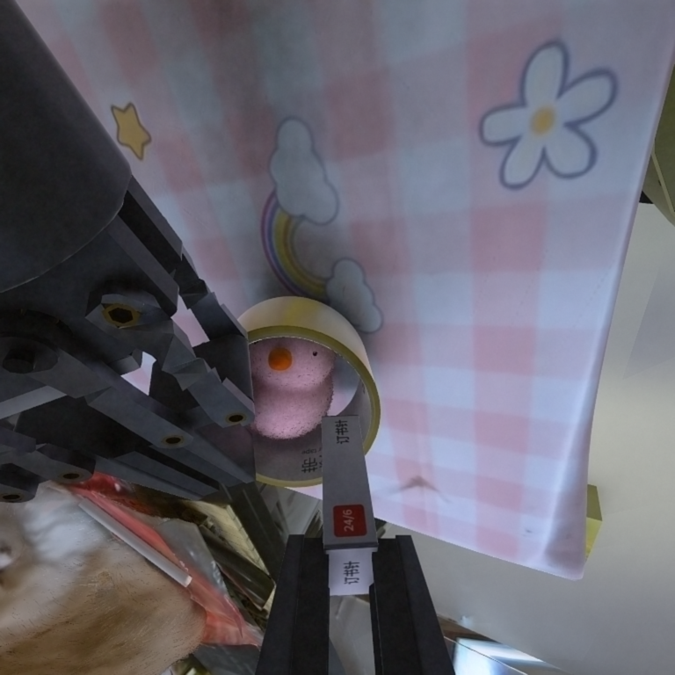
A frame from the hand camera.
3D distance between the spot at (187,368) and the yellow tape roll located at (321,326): 0.074 m
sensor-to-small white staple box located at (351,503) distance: 0.109 m
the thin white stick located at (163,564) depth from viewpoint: 0.409 m
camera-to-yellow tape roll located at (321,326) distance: 0.149 m
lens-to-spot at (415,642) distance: 0.078 m
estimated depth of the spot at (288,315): 0.151 m
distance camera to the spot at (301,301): 0.174 m
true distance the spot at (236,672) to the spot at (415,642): 0.981 m
